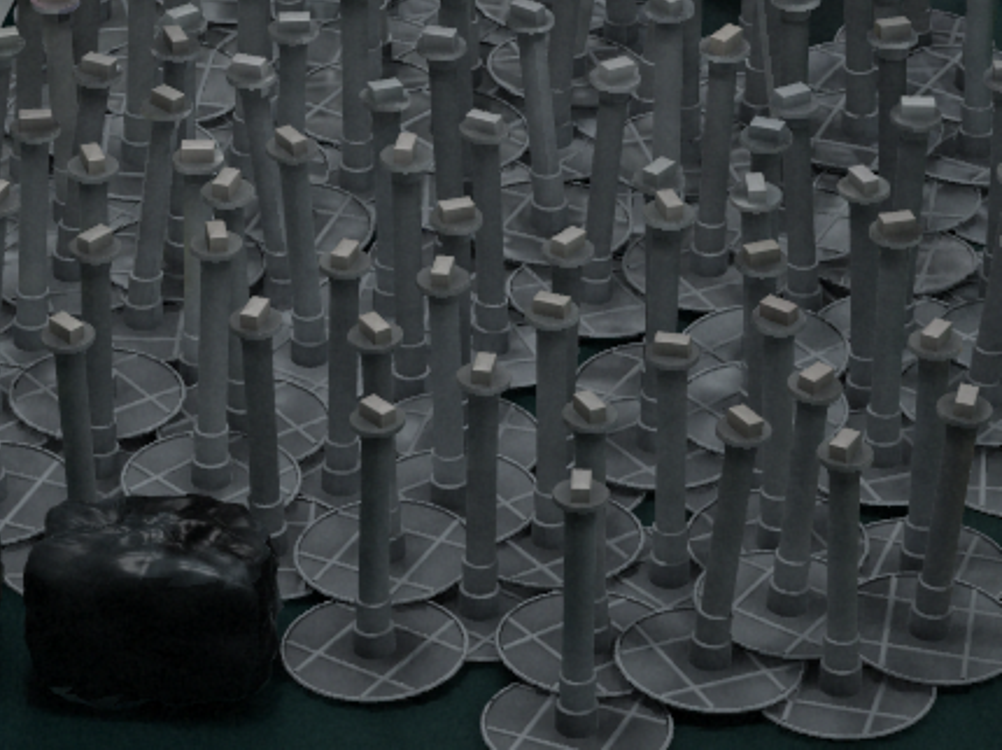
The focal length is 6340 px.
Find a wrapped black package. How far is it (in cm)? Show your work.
Position in the image: (133, 630)
Edges: (23, 600), (281, 600)
Span in the image = 281 - 23 = 258 px
Actual span: about 13.3 cm
Distance = focal length * actual span / span in the image = 6340 * 13.3 / 258 = 326.8 cm
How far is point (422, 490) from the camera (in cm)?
336.5
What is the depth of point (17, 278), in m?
3.57
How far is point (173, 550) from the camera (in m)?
3.17
